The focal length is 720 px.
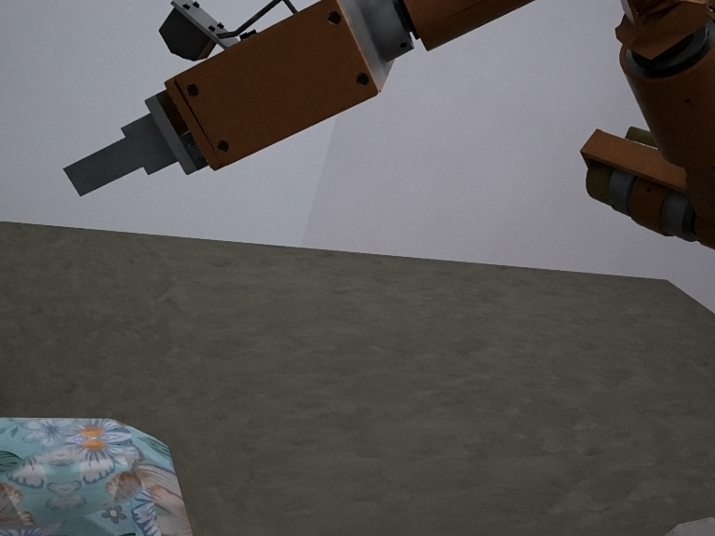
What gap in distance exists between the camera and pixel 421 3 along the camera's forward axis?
33.8 centimetres

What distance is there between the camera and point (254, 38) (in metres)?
0.30

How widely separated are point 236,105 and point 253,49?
0.98 inches

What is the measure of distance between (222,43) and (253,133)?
0.254ft

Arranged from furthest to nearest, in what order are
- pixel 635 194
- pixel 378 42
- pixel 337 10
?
pixel 635 194 → pixel 378 42 → pixel 337 10

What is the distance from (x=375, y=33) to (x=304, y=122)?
0.237 ft

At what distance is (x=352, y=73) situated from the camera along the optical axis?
29.8 cm

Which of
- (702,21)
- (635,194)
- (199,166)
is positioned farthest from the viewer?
(635,194)

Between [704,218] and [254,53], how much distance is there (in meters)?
0.42

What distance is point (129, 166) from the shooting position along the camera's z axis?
35.2 centimetres

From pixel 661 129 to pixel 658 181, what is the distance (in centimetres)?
12.7

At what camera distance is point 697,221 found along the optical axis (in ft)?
1.90

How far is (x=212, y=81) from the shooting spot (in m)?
0.30

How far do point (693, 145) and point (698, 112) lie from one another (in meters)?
0.03

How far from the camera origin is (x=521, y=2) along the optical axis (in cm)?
34.3

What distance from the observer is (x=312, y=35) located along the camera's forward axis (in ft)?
0.96

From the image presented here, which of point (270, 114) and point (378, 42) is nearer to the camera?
point (270, 114)

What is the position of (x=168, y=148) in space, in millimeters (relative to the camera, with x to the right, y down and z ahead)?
(-91, -57, 344)

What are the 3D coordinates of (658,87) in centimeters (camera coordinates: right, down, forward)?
(18.1, -10.9, 43.4)

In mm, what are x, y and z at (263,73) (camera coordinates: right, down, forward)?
(-40, -82, 302)

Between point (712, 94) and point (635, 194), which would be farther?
point (635, 194)

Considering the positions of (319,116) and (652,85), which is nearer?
(319,116)

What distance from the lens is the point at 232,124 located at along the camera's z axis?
312 millimetres
